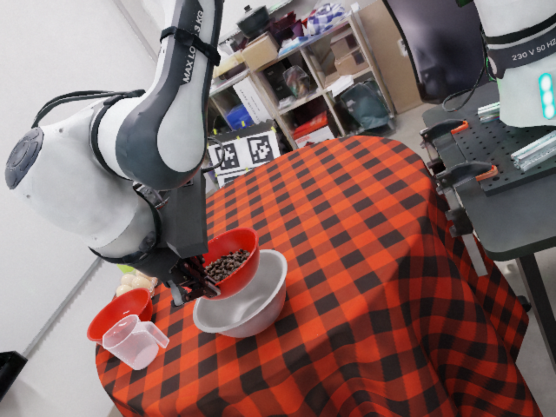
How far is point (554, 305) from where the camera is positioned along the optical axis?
4.439 ft

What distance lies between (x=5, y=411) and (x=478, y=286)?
1635 mm

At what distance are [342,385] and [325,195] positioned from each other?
18.08 inches

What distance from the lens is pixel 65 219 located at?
474 mm

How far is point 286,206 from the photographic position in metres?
1.131

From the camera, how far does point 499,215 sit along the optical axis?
0.675 m

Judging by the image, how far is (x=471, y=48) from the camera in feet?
4.472

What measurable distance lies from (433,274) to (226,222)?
0.629m

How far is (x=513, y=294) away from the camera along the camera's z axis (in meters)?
1.029

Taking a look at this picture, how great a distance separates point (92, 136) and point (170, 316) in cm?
59.7

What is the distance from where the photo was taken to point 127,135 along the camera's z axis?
43.2 centimetres

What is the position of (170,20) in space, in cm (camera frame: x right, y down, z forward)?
(-11.5, -20.2, 46.5)

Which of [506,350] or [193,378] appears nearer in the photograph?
[193,378]

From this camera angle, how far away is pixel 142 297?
1.058m

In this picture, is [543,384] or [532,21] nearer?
[532,21]

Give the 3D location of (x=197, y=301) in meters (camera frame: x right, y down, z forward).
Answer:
(-0.152, 0.177, 0.820)

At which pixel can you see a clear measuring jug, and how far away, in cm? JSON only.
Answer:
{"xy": [131, 350], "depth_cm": 84.1}

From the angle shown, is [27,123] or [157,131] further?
[27,123]
